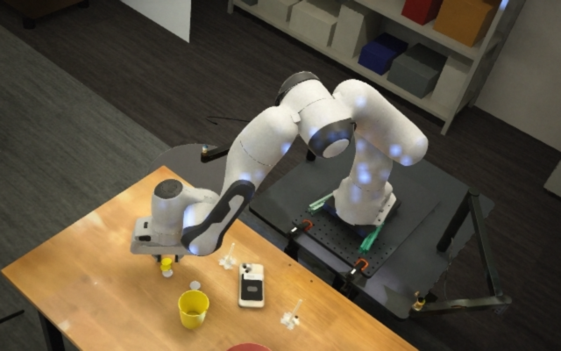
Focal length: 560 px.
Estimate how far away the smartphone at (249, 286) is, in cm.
159.0
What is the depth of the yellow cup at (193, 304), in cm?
140.7
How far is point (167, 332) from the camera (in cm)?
144.9
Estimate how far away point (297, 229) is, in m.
1.696
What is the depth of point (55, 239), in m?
1.595
